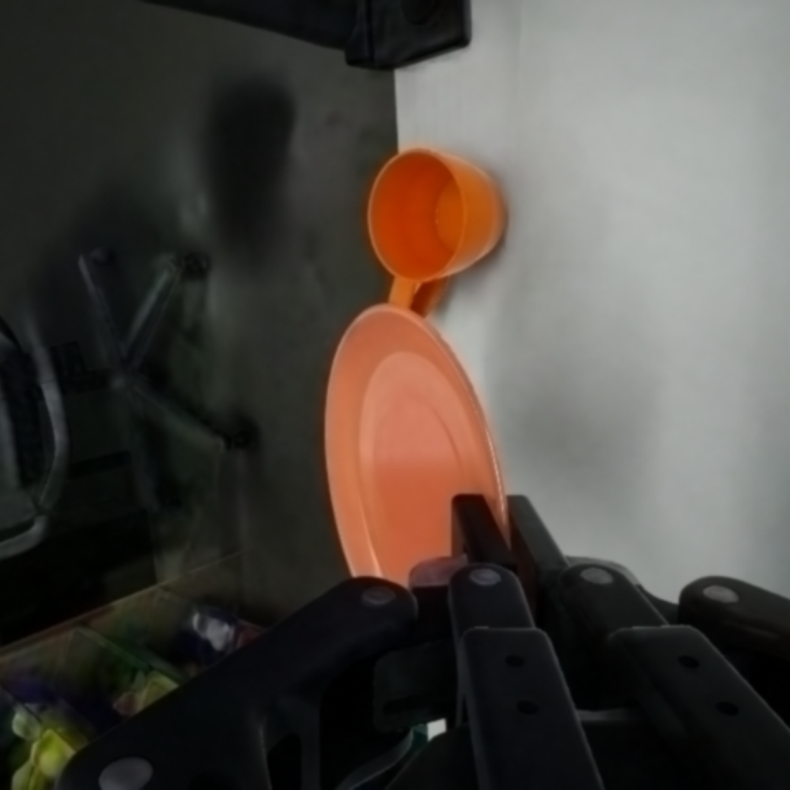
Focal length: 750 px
Does the hand's line of travel pass the orange mug at a distance of 3 cm or less? Write 1 for yes and 0 for no. -> 0
distance from camera to the orange mug? -> About 35.0 cm
